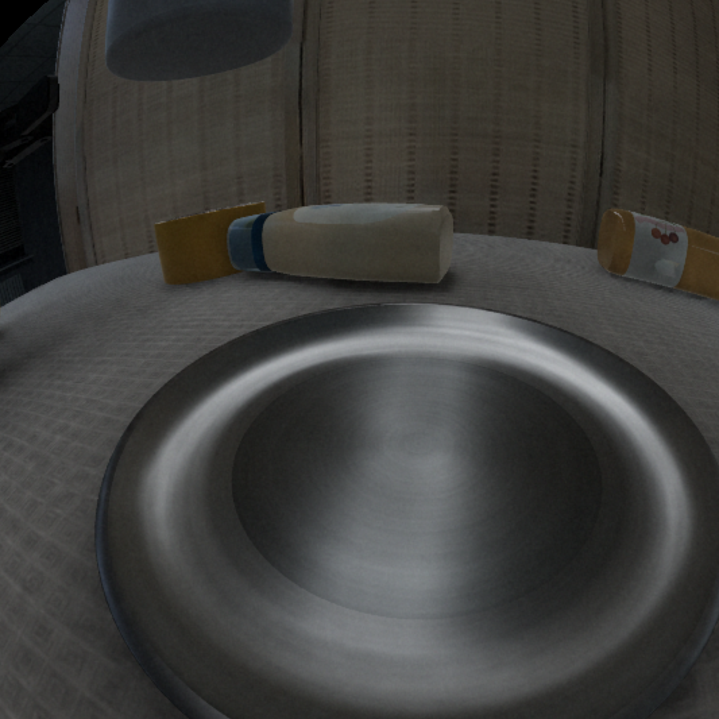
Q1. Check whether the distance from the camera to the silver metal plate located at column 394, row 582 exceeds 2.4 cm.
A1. yes

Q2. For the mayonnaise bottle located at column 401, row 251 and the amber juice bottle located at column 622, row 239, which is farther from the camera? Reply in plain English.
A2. Farther: the amber juice bottle

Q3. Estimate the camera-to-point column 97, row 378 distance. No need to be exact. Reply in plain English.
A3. Somewhere near 13 cm.

